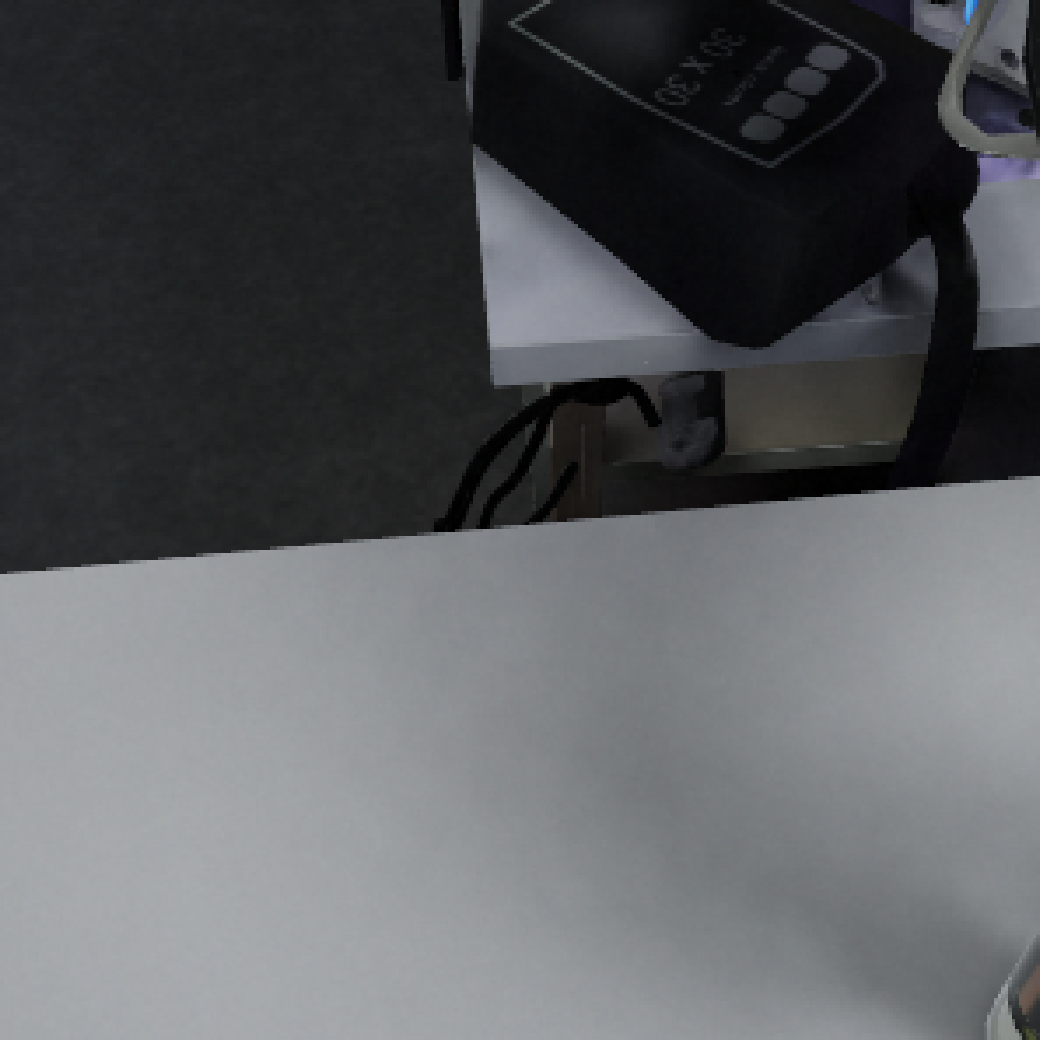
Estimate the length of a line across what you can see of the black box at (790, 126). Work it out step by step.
Actual span ≈ 14.8 cm
Edge pixels: (654, 290), (882, 17)
Span in pixels = √((882 - 654)² + (290 - 17)²) = 356 px
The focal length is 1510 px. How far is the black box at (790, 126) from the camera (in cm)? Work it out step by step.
Depth = focal length × actual span / span in pixels = 1510 × 14.8 / 356 = 62.8 cm
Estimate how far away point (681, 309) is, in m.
0.623
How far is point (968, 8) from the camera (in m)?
0.679
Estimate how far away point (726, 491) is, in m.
1.237
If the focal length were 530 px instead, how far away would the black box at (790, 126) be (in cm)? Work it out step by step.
Depth = focal length × actual span / span in pixels = 530 × 14.8 / 356 = 22.0 cm
